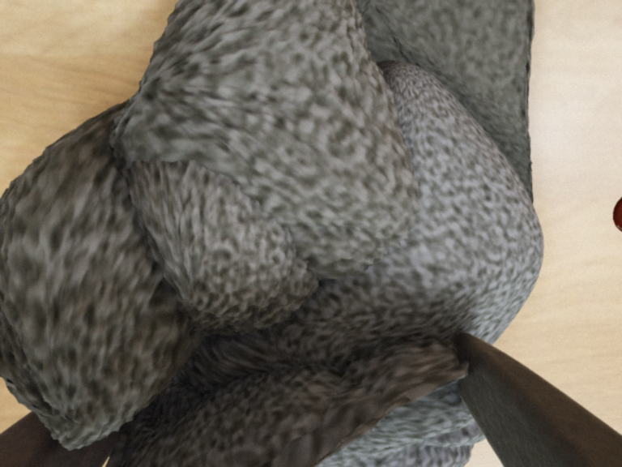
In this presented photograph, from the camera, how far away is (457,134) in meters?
0.10

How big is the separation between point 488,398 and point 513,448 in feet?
0.04

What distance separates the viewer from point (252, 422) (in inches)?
3.57

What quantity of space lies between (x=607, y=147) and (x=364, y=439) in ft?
0.41

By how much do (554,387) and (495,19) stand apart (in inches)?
3.95

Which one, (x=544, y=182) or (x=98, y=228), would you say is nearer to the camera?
(x=98, y=228)

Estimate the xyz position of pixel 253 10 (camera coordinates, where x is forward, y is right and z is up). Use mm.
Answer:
(71, -10, 41)

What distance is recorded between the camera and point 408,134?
96 millimetres

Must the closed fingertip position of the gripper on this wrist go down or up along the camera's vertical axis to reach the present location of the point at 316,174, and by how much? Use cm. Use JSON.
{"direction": "up", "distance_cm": 5.0}

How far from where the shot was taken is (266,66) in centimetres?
7.4

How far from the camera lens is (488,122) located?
0.12m

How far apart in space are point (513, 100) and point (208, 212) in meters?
0.10

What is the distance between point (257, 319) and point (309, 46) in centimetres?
5.9

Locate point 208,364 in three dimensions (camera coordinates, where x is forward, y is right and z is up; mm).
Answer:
(115, -30, -39)

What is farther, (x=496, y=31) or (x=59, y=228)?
(x=496, y=31)

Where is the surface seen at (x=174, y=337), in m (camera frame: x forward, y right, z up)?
(0.082, -0.029, -0.022)

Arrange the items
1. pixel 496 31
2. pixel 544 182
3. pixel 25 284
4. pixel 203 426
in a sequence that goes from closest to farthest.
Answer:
pixel 25 284
pixel 203 426
pixel 496 31
pixel 544 182

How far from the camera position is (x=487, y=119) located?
0.12 m

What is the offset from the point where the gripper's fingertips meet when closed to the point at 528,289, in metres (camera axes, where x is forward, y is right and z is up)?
(0.002, 0.069, 0.021)

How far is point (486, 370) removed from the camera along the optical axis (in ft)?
0.31

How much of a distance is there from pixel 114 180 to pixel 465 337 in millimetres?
95

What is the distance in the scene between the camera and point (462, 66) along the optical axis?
11.8 cm

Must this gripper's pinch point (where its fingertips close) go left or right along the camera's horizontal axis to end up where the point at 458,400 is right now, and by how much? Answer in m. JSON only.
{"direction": "right", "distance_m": 0.045}

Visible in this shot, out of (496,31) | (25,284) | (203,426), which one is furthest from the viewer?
(496,31)

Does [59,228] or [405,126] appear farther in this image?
[405,126]

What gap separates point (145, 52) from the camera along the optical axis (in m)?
0.12

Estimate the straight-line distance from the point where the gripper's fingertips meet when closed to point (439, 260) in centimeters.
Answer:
5.0
